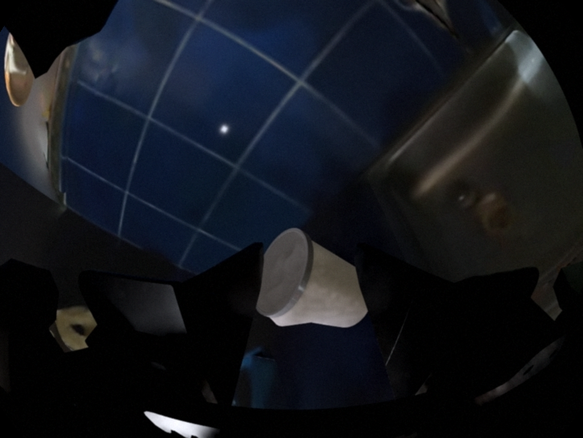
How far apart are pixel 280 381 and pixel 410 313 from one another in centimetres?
41.1

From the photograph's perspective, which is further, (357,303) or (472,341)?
(357,303)

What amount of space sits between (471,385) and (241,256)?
8.1cm

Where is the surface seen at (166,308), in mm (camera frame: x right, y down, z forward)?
(-23, 17, 38)

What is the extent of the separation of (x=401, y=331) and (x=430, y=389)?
2.2cm

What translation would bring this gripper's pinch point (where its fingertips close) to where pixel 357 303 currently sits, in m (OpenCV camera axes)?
(0.077, 0.093, 0.177)

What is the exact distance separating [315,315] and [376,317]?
196 mm

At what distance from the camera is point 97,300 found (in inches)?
1.54

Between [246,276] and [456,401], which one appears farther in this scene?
[246,276]

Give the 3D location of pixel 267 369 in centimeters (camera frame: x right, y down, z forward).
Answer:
(-4.5, 27.7, 37.7)

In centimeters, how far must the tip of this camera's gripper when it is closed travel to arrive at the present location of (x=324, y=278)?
15.8

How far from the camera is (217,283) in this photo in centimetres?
6.4

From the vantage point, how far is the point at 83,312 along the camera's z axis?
307 millimetres

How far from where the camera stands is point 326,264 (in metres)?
0.269

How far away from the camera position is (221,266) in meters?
0.077

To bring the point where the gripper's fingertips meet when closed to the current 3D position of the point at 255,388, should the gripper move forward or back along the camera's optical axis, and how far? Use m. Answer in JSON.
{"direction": "forward", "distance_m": 0.224}

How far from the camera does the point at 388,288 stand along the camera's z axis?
0.076 meters

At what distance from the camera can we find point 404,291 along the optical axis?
66 mm

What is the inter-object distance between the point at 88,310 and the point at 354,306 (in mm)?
477

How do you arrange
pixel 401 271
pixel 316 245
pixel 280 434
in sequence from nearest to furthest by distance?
pixel 280 434
pixel 401 271
pixel 316 245

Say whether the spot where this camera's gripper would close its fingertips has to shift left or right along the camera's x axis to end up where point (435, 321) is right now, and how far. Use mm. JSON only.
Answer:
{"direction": "right", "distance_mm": 28}

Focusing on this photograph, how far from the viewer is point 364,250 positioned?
0.097 meters

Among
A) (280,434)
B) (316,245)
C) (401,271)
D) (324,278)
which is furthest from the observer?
(316,245)

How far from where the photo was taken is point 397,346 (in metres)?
0.066

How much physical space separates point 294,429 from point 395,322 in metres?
0.057

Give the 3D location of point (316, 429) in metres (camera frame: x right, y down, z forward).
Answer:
(0.003, 0.029, 0.024)

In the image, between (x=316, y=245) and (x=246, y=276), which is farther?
(x=316, y=245)
